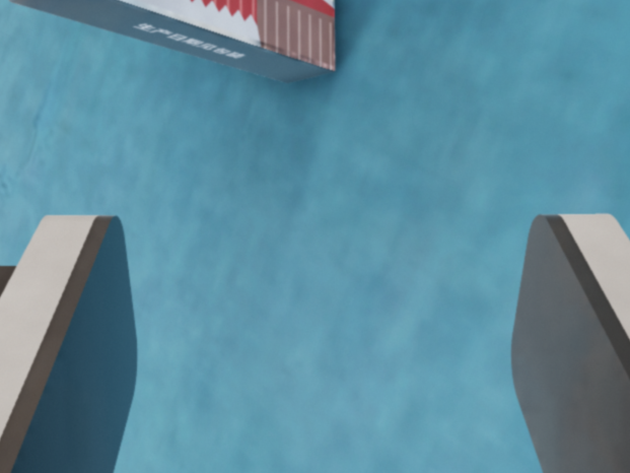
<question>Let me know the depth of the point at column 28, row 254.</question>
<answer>Roughly 0.077 m</answer>
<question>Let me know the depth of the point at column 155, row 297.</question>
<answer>Roughly 0.306 m</answer>
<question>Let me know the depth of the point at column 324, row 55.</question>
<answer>Roughly 0.254 m</answer>
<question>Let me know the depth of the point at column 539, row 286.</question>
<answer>Roughly 0.086 m</answer>
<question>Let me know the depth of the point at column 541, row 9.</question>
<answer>Roughly 0.216 m</answer>
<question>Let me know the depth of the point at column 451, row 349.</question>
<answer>Roughly 0.226 m</answer>
